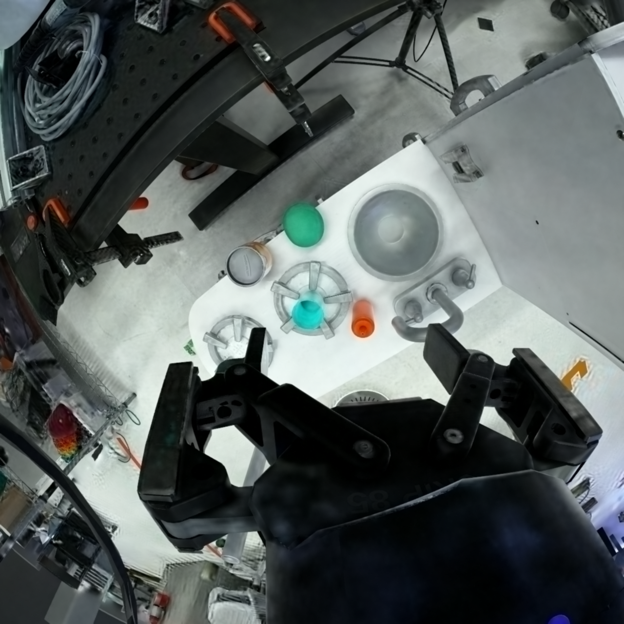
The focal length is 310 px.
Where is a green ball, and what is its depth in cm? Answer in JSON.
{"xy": [298, 217], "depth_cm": 43.7}
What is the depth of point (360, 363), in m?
0.576
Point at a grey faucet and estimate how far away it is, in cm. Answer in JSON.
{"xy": [453, 326], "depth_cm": 36.7}
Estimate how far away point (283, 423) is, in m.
0.086
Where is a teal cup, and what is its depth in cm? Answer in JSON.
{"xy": [304, 317], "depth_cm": 50.7}
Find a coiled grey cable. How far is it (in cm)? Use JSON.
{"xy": [92, 51], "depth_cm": 16.6}
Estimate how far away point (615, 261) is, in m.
0.161
